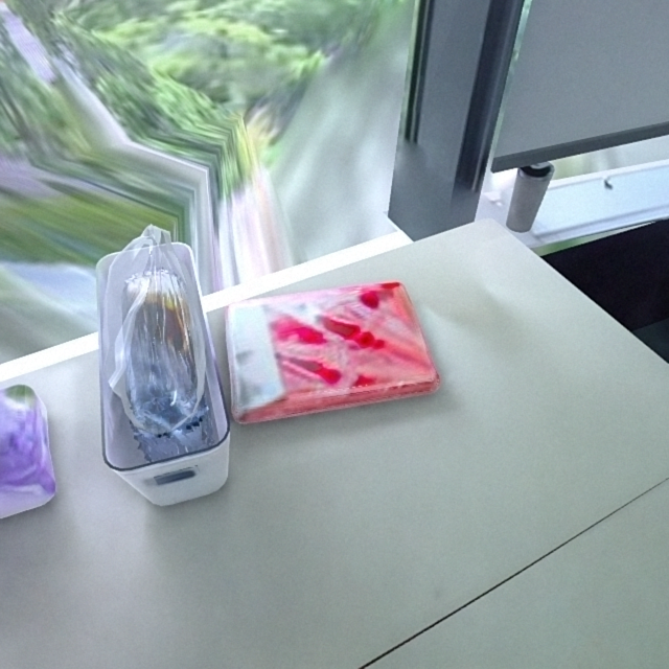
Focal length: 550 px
Quick one: depth of the grey cylinder seen at <521, 207>? Measure in meters.
Answer: 1.261 m
Quick one: depth of the point at <612, 330>? Measure in meters.
Answer: 0.642 m
Quick one: depth of the clear plastic package seen at <150, 279>? Measure in meters.
Answer: 0.478 m
Quick one: depth of the point at <48, 554>? Measure in meters.
Answer: 0.461 m
Quick one: depth of the red package seen at <295, 343>? Measure in meters.
Answer: 0.586 m
Quick one: depth of the point at <629, 522>? Measure in meters.
Answer: 0.486 m
